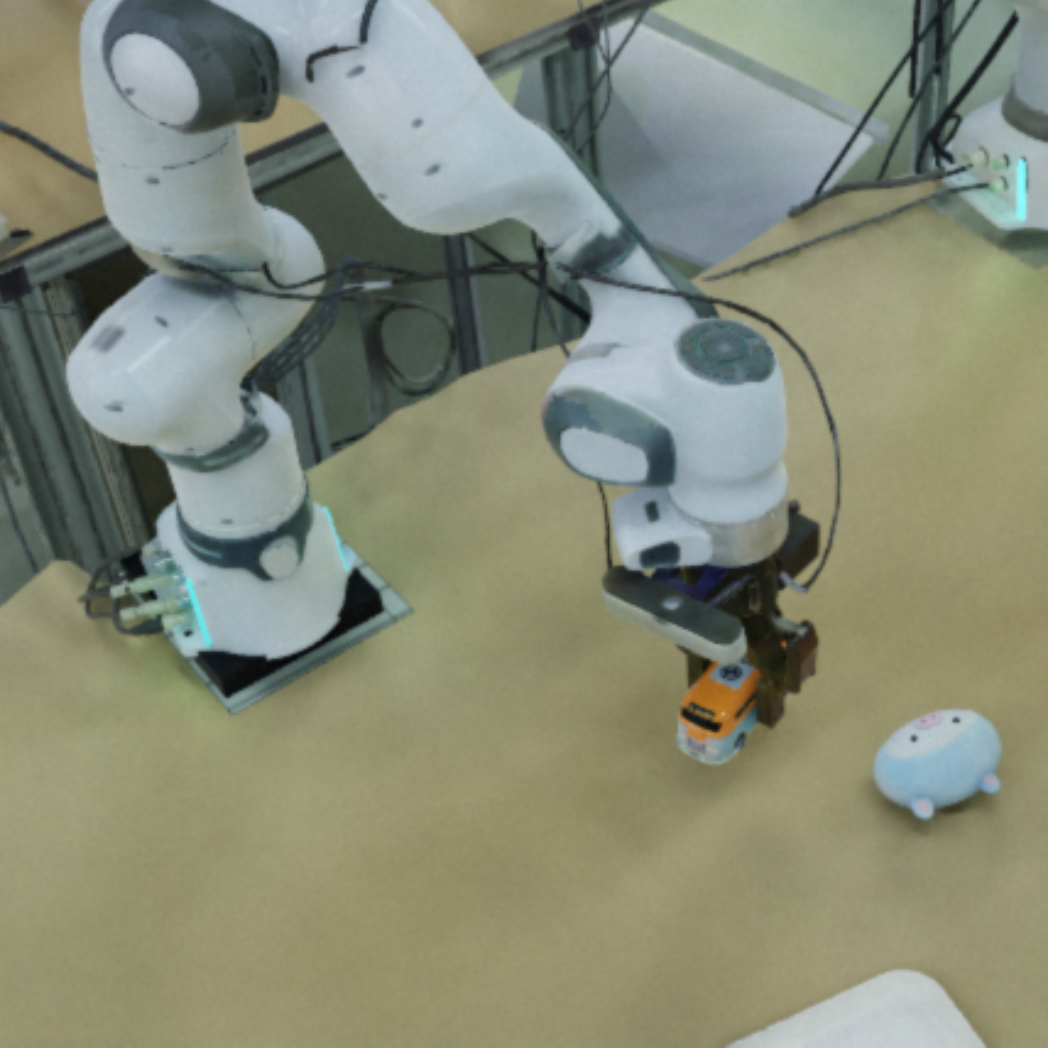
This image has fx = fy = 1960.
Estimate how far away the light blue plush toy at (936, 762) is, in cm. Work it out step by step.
Physical size ≈ 10.8 cm
Opposite edges: (877, 786), (999, 738)
Size in the image = √((999 − 877)² + (786 − 738)²) = 131 px
Depth = focal length × physical size / size in the image = 1960 × 10.8 / 131 = 161.6 cm
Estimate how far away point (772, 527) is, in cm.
145.0
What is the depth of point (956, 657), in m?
1.75
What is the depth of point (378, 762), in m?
1.71
